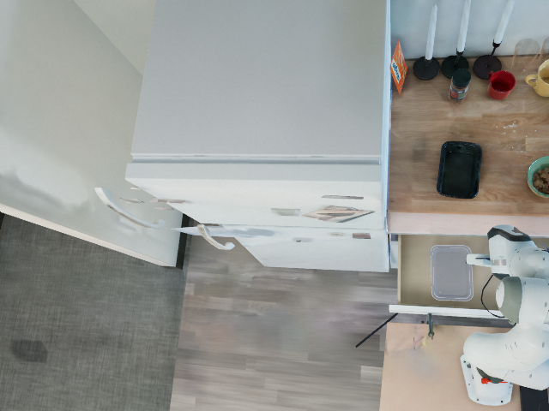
measured depth of the white refrigerator @ x=311, y=191	4 feet
